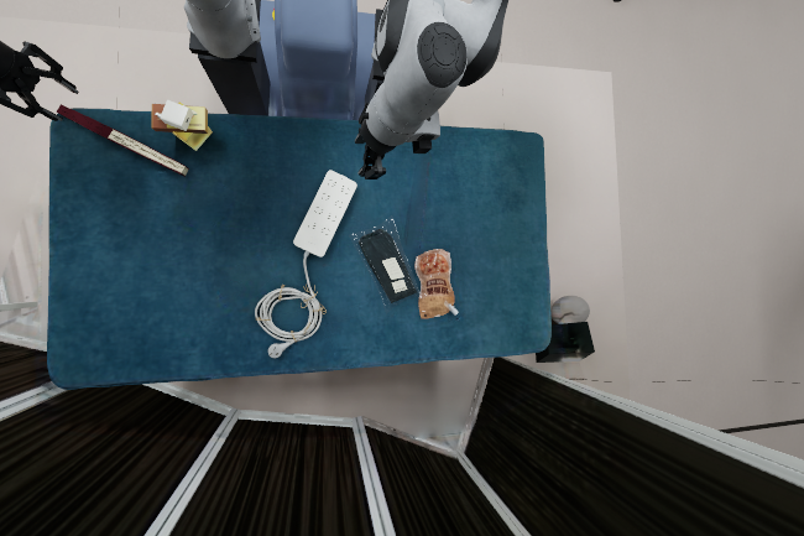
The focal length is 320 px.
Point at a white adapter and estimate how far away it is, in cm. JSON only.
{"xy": [175, 115], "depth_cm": 76.0}
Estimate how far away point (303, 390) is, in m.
1.540
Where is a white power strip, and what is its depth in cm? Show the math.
Pixel: (313, 233)
Edges: (304, 257), (344, 175)
Span in pixels = √((344 − 304)² + (257 − 175)²) = 91 px
Real span ≈ 25.3 cm
Depth = focal length × real span ÷ span in pixels = 320 × 25.3 ÷ 91 = 89.0 cm
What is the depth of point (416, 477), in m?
1.224
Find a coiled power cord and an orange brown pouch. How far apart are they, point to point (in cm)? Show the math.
Coiled power cord: pixel (277, 350), depth ≈ 87.0 cm
Orange brown pouch: pixel (437, 296), depth ≈ 95.0 cm
Offset across the image ≈ 46.4 cm
Depth offset = 95.0 − 87.0 = 8.0 cm
Total distance = √(offset across the image² + depth offset²) = √(46.4² + 8.0²) = 47.1 cm
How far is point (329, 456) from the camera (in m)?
1.219
